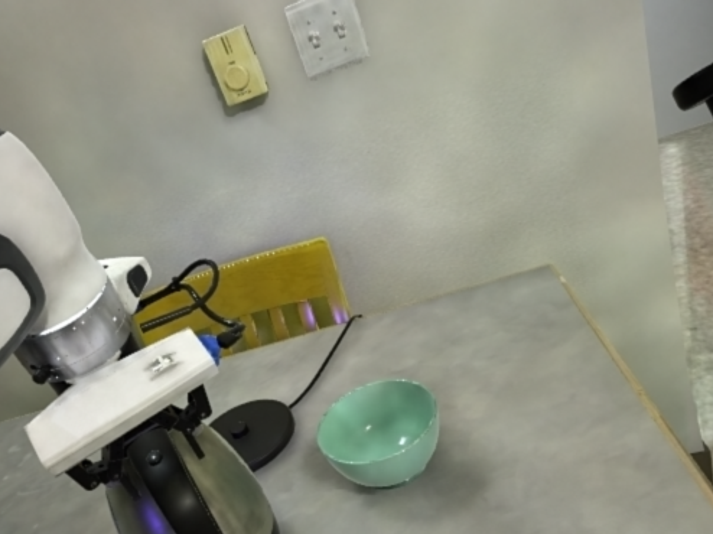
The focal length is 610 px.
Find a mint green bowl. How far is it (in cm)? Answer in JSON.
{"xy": [370, 420], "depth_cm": 79.3}
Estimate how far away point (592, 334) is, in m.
0.83
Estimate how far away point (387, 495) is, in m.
0.71
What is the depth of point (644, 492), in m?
0.59
